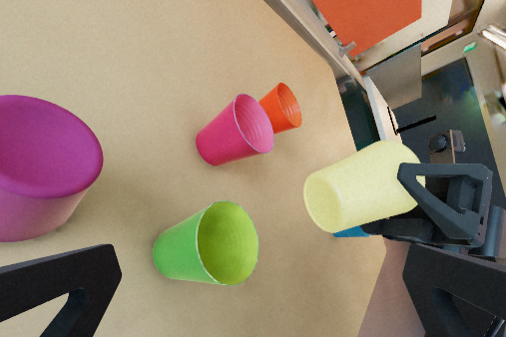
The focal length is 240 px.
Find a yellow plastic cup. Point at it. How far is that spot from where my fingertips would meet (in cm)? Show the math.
Where the fingertips would meet: pixel (261, 260), depth ≈ 8.2 cm
Yellow plastic cup: pixel (356, 202), depth ≈ 18.8 cm
Ahead = object depth - fingertip depth = 18.8 - 8.2 = 10.6 cm
Right of the fingertips ≈ 7.0 cm
Down from the fingertips ≈ -2.0 cm
Distance = sqrt(ahead^2 + right^2 + down^2) = sqrt(10.6^2 + 7.0^2 + (-2.0)^2) = 12.9 cm
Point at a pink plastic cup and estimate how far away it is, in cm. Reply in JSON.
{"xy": [232, 144], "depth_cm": 28.4}
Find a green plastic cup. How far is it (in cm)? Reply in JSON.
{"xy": [217, 242], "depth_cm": 26.8}
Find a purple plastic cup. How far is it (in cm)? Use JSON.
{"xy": [45, 162], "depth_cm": 12.3}
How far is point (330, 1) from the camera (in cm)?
79.3
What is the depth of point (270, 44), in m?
0.607
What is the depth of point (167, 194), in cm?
26.9
